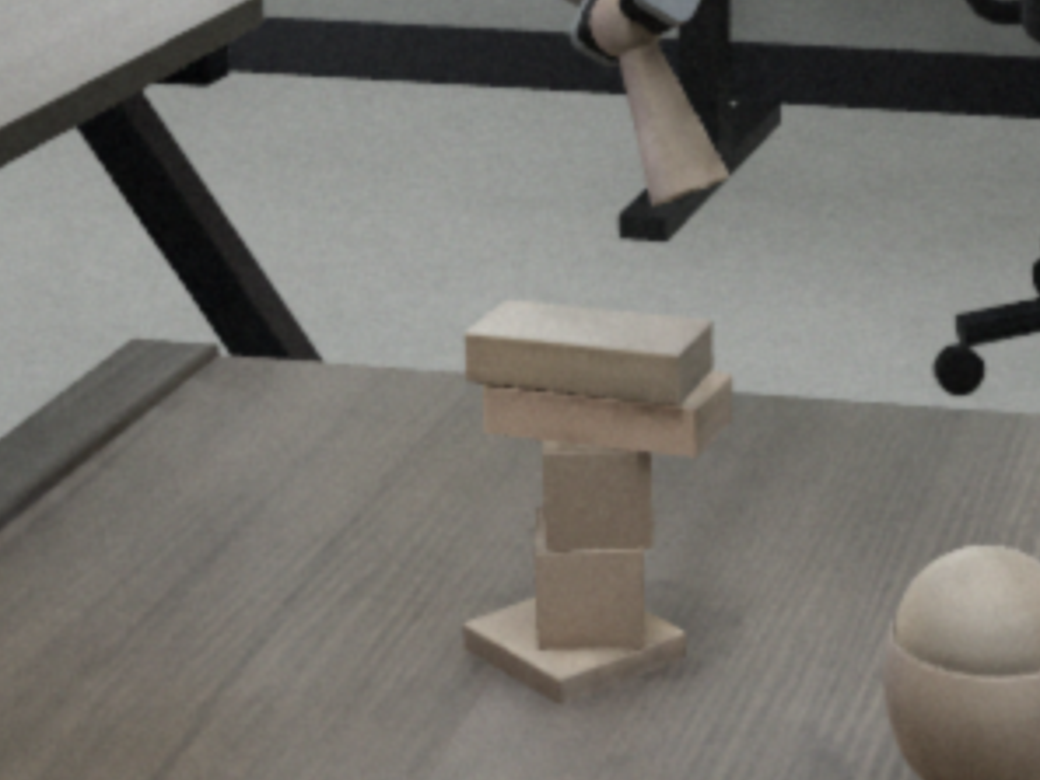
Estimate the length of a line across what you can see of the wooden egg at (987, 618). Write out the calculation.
Physical span ≈ 3.1 cm
Opposite edges: (987, 545), (987, 675)
Span in pixels = 675 - 545 = 130 px
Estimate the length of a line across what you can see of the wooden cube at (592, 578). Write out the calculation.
Physical span ≈ 3.0 cm
Opposite edges: (535, 578), (644, 578)
Span in pixels = 644 - 535 = 109 px
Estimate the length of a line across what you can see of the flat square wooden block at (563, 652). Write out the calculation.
Physical span ≈ 5.6 cm
Opposite edges: (466, 641), (661, 664)
Span in pixels = √((661 - 466)² + (664 - 641)²) = 196 px
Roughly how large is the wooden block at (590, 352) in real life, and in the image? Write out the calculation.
Physical span ≈ 6.7 cm
Opposite edges: (465, 340), (714, 364)
Span in pixels = √((714 - 465)² + (364 - 340)²) = 250 px
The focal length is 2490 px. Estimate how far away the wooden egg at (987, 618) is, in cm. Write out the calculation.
Distance = focal length × physical span / span in pixels = 2490 × 3.1 / 130 = 59.4 cm
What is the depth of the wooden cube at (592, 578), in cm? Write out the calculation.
Distance = focal length × physical span / span in pixels = 2490 × 3.0 / 109 = 68.5 cm
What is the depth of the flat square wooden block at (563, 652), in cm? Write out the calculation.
Distance = focal length × physical span / span in pixels = 2490 × 5.6 / 196 = 71.1 cm
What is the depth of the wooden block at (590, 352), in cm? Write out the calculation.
Distance = focal length × physical span / span in pixels = 2490 × 6.7 / 250 = 66.7 cm
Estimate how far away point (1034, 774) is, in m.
0.573
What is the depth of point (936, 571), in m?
0.574
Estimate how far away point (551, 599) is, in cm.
68.1
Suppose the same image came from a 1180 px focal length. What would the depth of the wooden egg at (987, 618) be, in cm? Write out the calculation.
Distance = focal length × physical span / span in pixels = 1180 × 3.1 / 130 = 28.1 cm
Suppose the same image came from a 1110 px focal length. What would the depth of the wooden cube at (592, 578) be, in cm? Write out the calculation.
Distance = focal length × physical span / span in pixels = 1110 × 3.0 / 109 = 30.6 cm
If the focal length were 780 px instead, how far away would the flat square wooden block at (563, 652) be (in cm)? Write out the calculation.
Distance = focal length × physical span / span in pixels = 780 × 5.6 / 196 = 22.3 cm
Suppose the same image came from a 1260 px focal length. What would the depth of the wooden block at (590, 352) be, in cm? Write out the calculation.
Distance = focal length × physical span / span in pixels = 1260 × 6.7 / 250 = 33.8 cm
